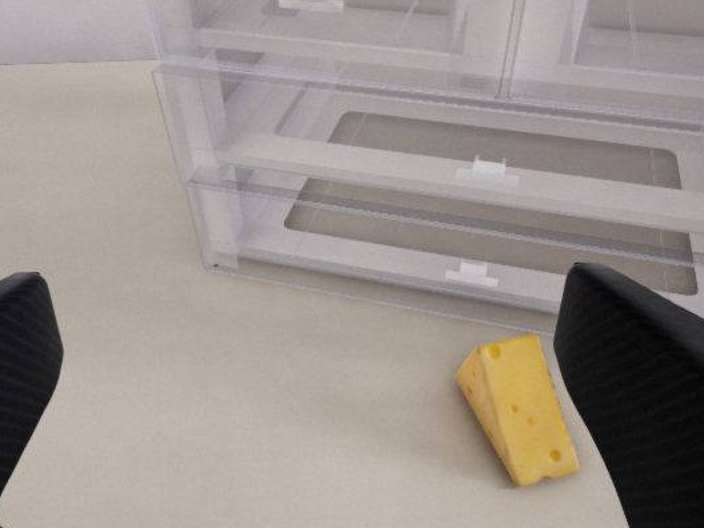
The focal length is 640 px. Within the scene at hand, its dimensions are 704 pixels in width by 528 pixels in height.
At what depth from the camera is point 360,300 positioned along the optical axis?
0.398 meters

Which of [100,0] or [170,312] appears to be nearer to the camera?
[170,312]

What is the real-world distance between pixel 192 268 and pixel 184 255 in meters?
0.015

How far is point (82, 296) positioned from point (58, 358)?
302 millimetres

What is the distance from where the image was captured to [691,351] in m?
0.088

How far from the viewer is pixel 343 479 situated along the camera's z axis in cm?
30.8

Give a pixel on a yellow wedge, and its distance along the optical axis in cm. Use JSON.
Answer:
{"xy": [507, 404], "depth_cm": 30.7}

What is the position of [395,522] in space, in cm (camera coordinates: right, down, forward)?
(2.0, 12.0, 29.3)

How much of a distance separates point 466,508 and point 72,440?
0.663ft

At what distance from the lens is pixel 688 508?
86 mm

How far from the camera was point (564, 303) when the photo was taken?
0.126 meters

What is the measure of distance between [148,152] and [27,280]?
43.7 cm

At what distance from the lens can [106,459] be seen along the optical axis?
1.039 ft

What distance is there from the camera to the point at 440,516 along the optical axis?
11.59 inches

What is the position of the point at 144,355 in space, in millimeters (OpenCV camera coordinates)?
(-121, 53, 366)

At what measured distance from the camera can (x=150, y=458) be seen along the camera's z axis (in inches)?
12.49

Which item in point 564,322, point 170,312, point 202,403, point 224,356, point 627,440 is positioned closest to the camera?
point 627,440

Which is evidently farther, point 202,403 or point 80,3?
point 80,3
